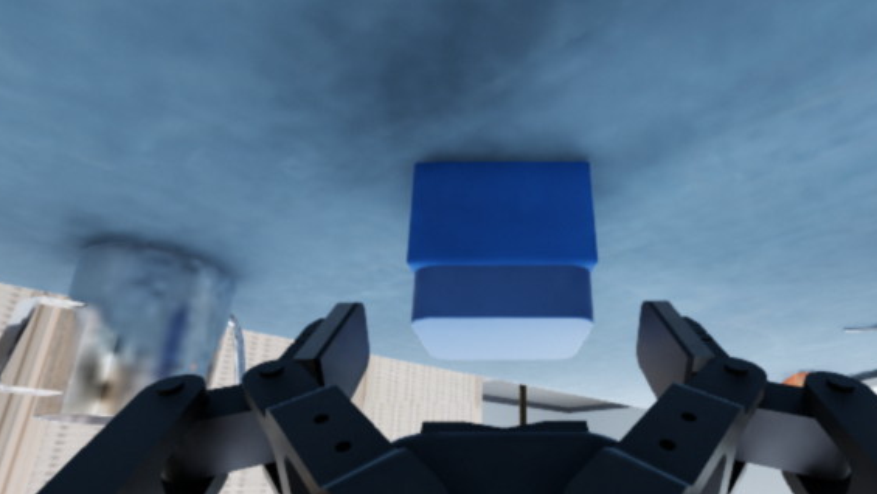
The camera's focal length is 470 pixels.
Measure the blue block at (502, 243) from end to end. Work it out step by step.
Actual span ~ 8.0 cm
Endpoints: (502, 161), (502, 360)
Span in the image = 360 - 161 = 199 px
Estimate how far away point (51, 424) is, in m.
0.72
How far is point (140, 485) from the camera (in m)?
0.08
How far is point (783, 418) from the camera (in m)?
0.10
